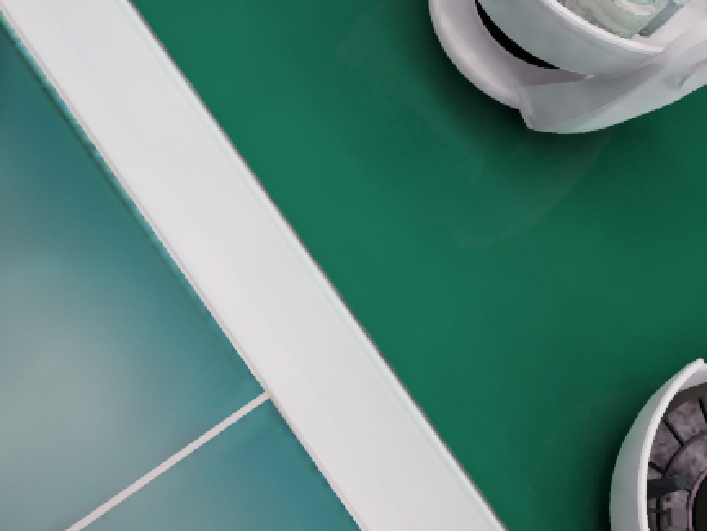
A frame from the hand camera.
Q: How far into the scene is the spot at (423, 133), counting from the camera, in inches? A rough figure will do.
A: about 15 inches
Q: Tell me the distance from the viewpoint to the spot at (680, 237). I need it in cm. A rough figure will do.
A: about 39 centimeters
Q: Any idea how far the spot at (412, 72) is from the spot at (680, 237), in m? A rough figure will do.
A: about 0.12 meters
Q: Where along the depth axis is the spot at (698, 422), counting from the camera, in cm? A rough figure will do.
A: about 36 centimeters
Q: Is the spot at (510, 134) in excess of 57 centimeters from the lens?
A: nope
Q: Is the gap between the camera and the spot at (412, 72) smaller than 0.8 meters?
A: yep
